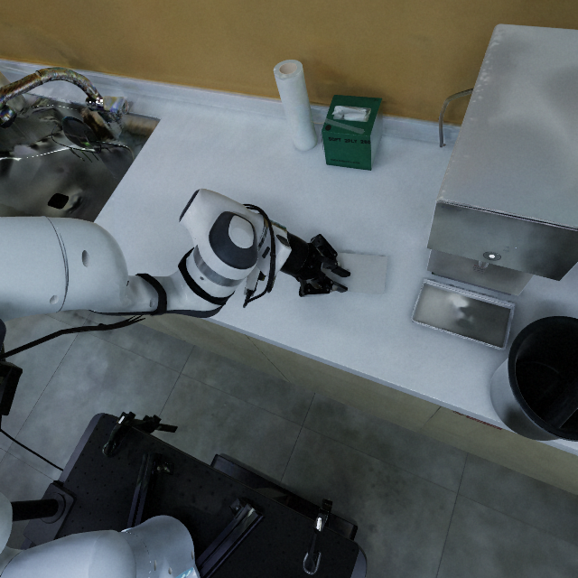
Q: The white paper towel roll — how long is it (centimeters)?
A: approximately 21.9 cm
Q: dist the white paper towel roll at 285,73 to the green tissue box at 353,145 (centimeters)?
A: approximately 22.0 cm
Q: For this image, determine the depth of the faucet. Measure in centimeters.
A: approximately 115.4 cm
Q: What's the distance from my viewpoint to the grey bin at 510,408 (centimeters)?
A: approximately 64.8 cm
Q: What's the grasp width for the drip tray at 473,321 (centimeters)?
A: approximately 9.2 cm
Q: How far is the drip tray at 473,321 located from the faucet at 107,107 (centimeters)?
A: approximately 110.4 cm
Q: How wide is the white paper towel roll, for grasping purposes (centimeters)?
A: approximately 6.1 cm
